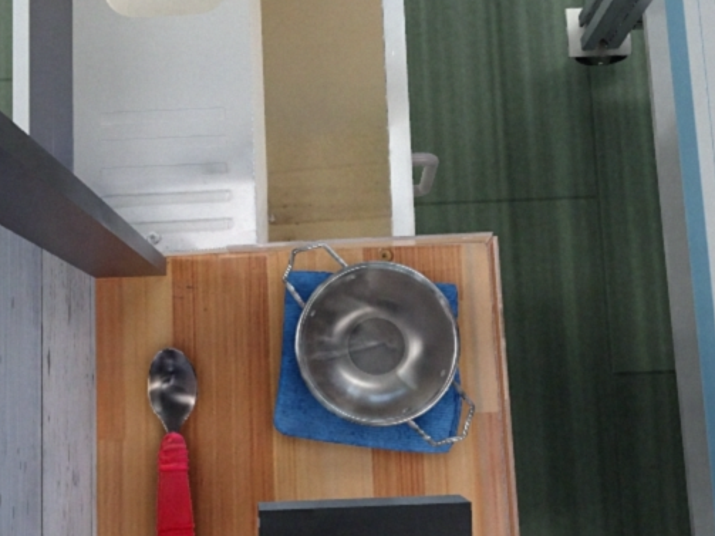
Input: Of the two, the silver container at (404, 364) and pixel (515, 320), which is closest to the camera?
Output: silver container at (404, 364)
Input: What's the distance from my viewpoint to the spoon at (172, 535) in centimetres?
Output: 65.6
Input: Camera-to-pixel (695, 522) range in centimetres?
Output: 99.6
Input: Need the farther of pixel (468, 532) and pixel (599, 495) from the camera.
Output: pixel (599, 495)
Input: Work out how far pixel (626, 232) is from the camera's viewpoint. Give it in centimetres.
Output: 122.6
